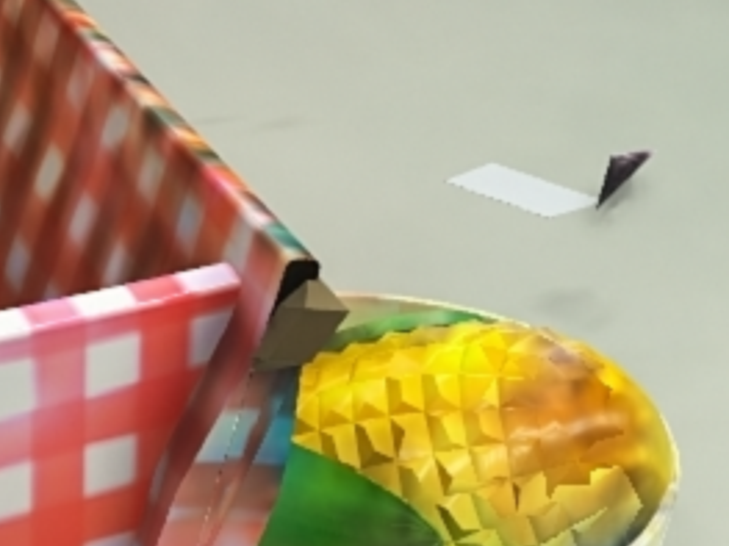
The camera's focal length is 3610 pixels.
Tell me the distance from the viewpoint to the point at <561, 51>. Reply in plain English.
62.2 centimetres from the camera.
how far apart the point at <561, 51> and the point at <73, 200>
Reply in plain English.
Roughly 25.4 centimetres in a straight line.
Is the separation between the point at <73, 200> and the camera under 74 centimetres?
yep
Depth reading at the point at <322, 18>? Reply in plain English.
It's 63.5 centimetres away.
Let me know the depth of the point at <367, 383>. Reply in plain English.
41.9 centimetres or so.
What's the distance from my viewpoint to the point at <694, 148>? Reply in plain English.
I'd estimate 58.9 centimetres.
what depth is the point at <320, 34> at
Reply in plain English.
62.9 centimetres or so.
In this picture, how far from the camera is the point at <724, 148>? Reply in plain English.
Estimated at 58.9 centimetres.
